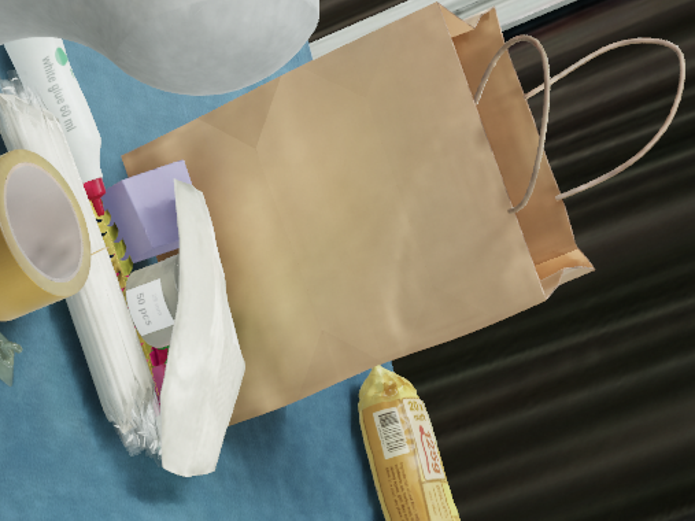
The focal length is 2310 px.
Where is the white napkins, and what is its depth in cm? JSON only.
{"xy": [187, 444], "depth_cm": 150.3}
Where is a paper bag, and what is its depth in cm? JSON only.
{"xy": [400, 207], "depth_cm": 153.9}
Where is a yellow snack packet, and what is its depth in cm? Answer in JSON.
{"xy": [398, 462], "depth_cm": 176.2}
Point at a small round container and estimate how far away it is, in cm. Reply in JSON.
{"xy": [144, 281], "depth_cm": 151.5}
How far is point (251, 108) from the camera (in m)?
1.585
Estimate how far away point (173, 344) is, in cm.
148.4
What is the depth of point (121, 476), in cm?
149.7
